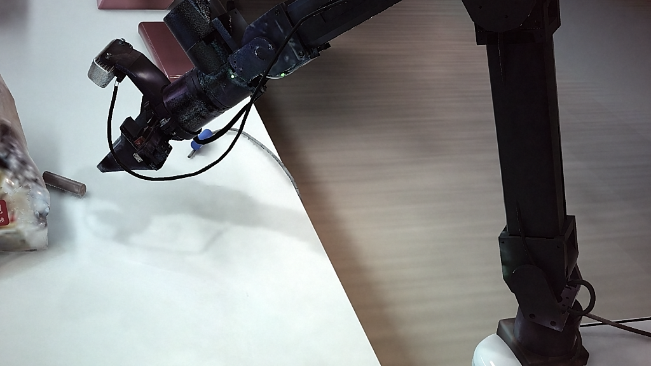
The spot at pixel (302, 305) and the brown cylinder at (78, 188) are three hundred twenty-eight millimetres apart.
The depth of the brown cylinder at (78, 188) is nine hundred ninety millimetres.
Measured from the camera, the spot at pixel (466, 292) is two thousand one hundred seventy-two millimetres away.
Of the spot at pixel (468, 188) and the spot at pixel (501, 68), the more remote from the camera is the spot at pixel (468, 188).
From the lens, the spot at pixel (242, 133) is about one thousand one hundred eighty-one millimetres away.
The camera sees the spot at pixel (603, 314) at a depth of two thousand one hundred fifty millimetres.
